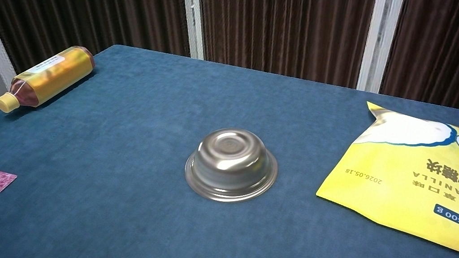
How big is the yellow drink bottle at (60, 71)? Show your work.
Physical size ≈ 17.7 cm
Opposite edges: (15, 97), (91, 54)
Size in pixels = sqrt((91 - 15)^2 + (97 - 54)^2) = 87 px
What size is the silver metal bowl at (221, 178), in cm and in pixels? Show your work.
Physical size ≈ 11.4 cm
Opposite edges: (199, 194), (262, 141)
Size in pixels = sqrt((262 - 199)^2 + (194 - 141)^2) = 82 px
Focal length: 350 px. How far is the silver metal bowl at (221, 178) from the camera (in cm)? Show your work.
Distance = focal length * physical size / size in pixels = 350 * 11.4 / 82 = 48.7 cm
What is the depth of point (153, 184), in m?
0.49
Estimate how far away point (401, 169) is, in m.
0.45
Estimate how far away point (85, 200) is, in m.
0.47
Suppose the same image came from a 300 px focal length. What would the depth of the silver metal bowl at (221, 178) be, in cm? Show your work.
Distance = focal length * physical size / size in pixels = 300 * 11.4 / 82 = 41.7 cm
